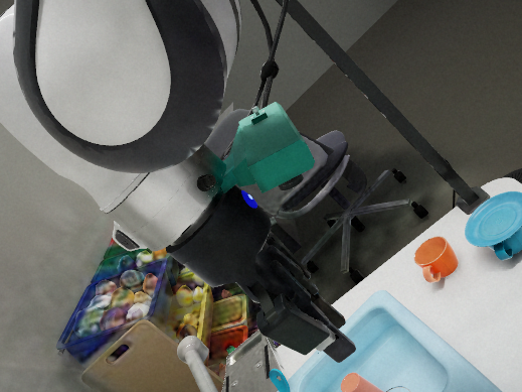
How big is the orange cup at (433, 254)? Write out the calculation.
Actual size ≈ 6.6 cm
Opposite edges: (425, 241), (446, 276)
Size in pixels = sqrt((446 - 425)^2 + (276 - 241)^2) = 41 px
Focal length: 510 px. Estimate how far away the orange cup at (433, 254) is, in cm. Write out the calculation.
Distance = focal length * actual size / size in pixels = 510 * 6.6 / 41 = 82.1 cm
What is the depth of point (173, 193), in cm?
34.4
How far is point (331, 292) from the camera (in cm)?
230.5
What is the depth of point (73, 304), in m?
1.789
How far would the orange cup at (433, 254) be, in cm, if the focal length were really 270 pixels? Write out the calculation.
Distance = focal length * actual size / size in pixels = 270 * 6.6 / 41 = 43.5 cm
